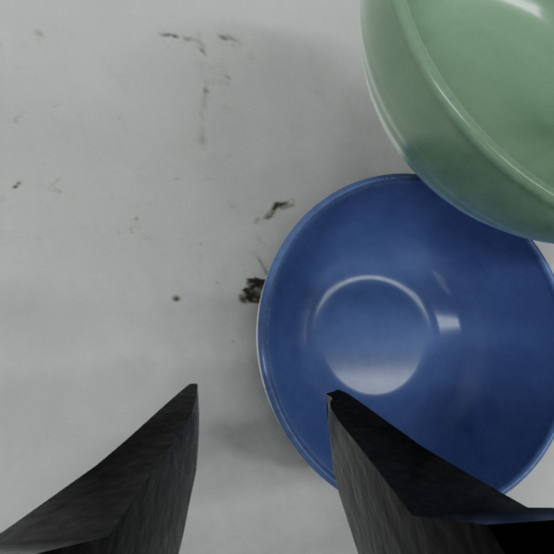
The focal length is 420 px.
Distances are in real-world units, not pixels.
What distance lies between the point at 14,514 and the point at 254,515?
0.102 meters

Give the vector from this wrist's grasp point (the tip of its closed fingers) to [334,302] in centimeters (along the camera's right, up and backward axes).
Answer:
(3.4, 2.6, -8.9)

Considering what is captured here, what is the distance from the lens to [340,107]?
0.241 metres

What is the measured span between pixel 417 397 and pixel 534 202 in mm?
140

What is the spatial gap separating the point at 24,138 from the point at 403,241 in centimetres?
19.4

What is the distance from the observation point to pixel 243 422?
201 millimetres

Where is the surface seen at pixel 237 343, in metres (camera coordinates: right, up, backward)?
(-0.019, -0.033, -0.207)

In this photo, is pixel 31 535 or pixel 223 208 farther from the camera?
pixel 223 208

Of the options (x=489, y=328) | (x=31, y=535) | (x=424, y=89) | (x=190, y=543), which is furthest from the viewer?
(x=489, y=328)

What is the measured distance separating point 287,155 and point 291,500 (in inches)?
6.89

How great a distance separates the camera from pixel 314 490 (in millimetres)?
202

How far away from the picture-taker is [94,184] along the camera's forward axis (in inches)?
8.15

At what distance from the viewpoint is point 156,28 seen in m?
0.228

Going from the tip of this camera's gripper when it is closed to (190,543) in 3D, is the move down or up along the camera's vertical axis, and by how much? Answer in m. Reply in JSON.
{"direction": "down", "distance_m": 0.081}

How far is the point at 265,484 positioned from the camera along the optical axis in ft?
0.650

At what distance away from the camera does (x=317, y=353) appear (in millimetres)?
207

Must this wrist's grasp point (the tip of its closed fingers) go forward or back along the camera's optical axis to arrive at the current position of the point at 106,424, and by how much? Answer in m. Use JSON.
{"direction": "forward", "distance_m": 0.065}

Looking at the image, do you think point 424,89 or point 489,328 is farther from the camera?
point 489,328

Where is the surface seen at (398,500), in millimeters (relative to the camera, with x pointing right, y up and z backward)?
(21, -38, -72)

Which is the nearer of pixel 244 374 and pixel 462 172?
pixel 462 172

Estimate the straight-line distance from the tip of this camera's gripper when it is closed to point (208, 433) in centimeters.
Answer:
8.6

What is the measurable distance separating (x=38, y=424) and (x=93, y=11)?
0.685 feet

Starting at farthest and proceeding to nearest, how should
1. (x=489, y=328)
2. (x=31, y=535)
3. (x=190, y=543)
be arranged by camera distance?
(x=489, y=328), (x=190, y=543), (x=31, y=535)

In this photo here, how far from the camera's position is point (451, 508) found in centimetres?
6.9

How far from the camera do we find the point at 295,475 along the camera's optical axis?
20.1cm

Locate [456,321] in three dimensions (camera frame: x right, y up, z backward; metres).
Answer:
(0.093, -0.023, -0.218)

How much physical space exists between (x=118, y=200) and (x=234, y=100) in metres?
0.083
